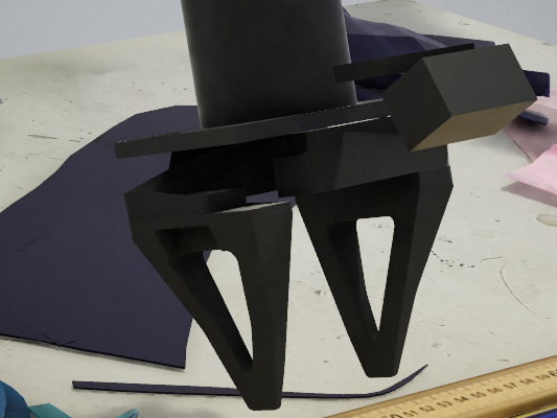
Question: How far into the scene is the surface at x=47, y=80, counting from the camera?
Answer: The camera is 130.6 centimeters from the surface at x=47, y=80.

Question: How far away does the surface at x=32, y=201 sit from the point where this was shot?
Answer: Depth: 111.2 centimeters.

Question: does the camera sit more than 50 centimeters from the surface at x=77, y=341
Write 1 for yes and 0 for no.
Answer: 1

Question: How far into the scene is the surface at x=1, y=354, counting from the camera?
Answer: Somewhere near 94.4 centimeters.

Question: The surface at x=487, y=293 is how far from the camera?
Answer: The depth is 108.8 centimeters.

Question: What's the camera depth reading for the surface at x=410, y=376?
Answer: 97.7 centimeters from the camera.

